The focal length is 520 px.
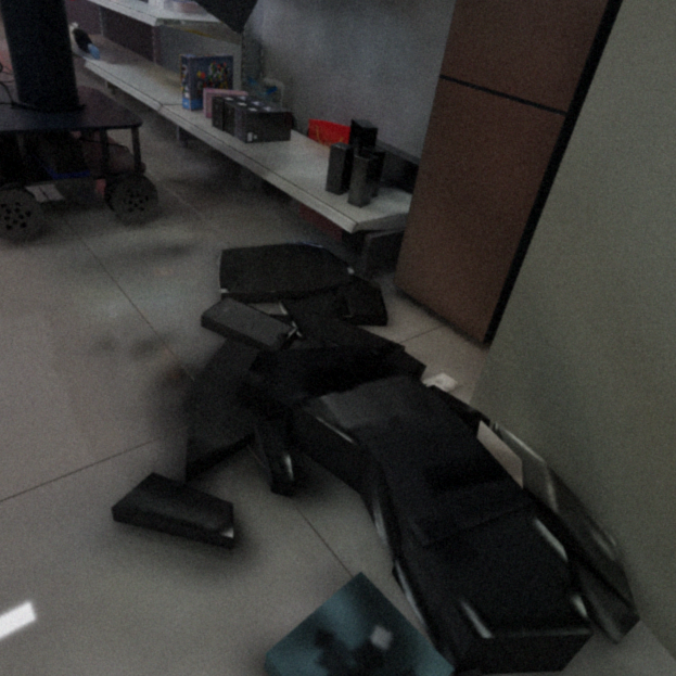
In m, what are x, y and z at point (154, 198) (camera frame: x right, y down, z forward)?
(-0.542, -0.414, 1.536)

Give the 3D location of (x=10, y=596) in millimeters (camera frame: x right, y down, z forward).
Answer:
(-413, 326, 654)

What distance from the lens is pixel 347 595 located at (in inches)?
26.43

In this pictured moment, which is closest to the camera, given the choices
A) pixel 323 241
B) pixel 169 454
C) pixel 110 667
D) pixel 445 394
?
pixel 110 667

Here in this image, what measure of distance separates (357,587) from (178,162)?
5.965 feet

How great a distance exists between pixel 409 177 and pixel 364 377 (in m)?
0.825

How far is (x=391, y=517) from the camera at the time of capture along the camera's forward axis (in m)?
0.750

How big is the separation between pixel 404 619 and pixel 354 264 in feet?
3.435

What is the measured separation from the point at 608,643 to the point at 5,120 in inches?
66.50

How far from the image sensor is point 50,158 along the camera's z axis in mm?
1418

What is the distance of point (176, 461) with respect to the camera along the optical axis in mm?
858

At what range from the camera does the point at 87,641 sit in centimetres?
62.3

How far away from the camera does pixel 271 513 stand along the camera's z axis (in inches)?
31.58

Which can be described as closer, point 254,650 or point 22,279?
point 254,650

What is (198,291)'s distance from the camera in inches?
50.91

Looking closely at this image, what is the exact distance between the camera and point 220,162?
2107 millimetres

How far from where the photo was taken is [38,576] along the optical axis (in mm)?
678

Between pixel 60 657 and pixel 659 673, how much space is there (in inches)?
29.85

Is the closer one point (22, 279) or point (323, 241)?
point (22, 279)

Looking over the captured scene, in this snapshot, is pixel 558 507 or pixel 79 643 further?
pixel 558 507

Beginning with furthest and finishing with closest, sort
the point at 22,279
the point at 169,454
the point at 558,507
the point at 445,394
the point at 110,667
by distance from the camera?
the point at 22,279 → the point at 445,394 → the point at 169,454 → the point at 558,507 → the point at 110,667

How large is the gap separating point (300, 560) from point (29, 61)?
145.0 cm

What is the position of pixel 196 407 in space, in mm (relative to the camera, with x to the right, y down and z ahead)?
(-253, 125, 930)
